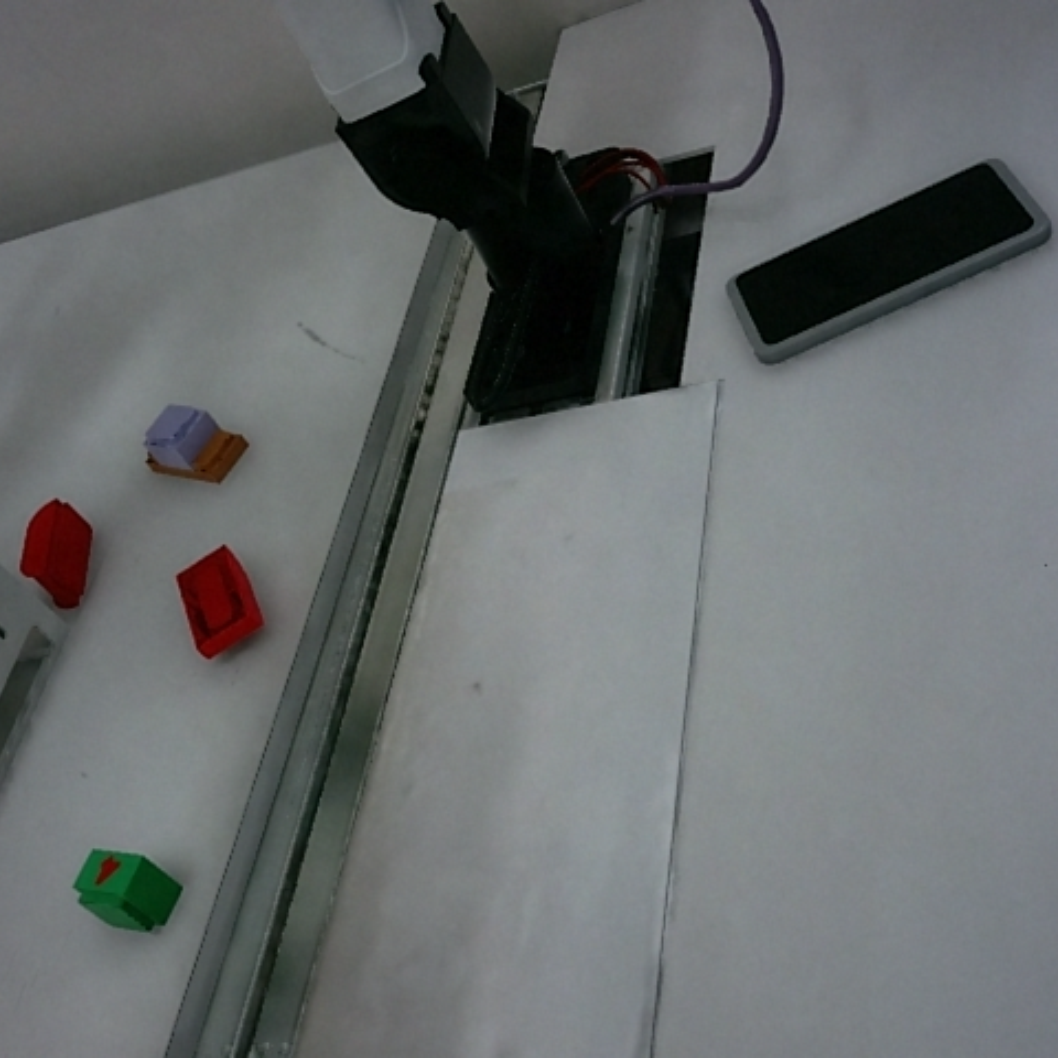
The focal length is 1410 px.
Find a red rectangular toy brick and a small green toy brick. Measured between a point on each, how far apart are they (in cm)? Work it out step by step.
Red rectangular toy brick: pixel (225, 622), depth ≈ 71.4 cm
Small green toy brick: pixel (142, 902), depth ≈ 61.7 cm
Difference in the image plane ≈ 11.7 cm
Depth difference = 71.4 - 61.7 = 9.7 cm
Distance = √(difference in the image plane² + depth difference²) = √(11.7² + 9.7²) = 15.2 cm
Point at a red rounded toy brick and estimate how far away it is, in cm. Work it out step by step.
Pixel: (49, 567)
Opposite edges: (24, 548), (87, 557)
Size in pixels = √((87 - 24)² + (557 - 548)²) = 64 px
True size ≈ 3.6 cm
Distance = focal length × true size / size in pixels = 1410 × 3.6 / 64 = 79.3 cm
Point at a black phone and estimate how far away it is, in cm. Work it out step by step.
Pixel: (854, 254)
Opposite edges: (740, 324), (1031, 194)
Size in pixels = √((1031 - 740)² + (324 - 194)²) = 319 px
True size ≈ 15.2 cm
Distance = focal length × true size / size in pixels = 1410 × 15.2 / 319 = 67.2 cm
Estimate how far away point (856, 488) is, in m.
0.623
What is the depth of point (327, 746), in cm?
69.5
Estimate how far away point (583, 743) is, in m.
0.593
